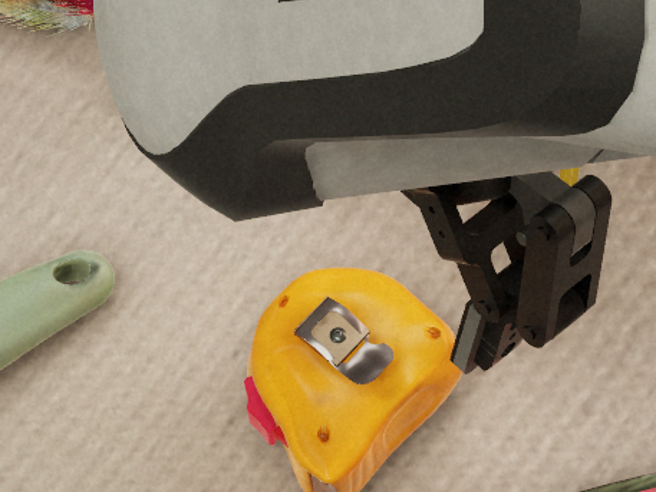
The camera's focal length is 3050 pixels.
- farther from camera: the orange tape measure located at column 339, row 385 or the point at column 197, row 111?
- The orange tape measure located at column 339, row 385.
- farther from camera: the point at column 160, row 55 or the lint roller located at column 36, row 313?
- The lint roller located at column 36, row 313.
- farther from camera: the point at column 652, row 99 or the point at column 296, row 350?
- The point at column 296, row 350.
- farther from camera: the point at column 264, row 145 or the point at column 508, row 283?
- The point at column 508, row 283.
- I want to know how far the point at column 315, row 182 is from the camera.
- ~0.718m.
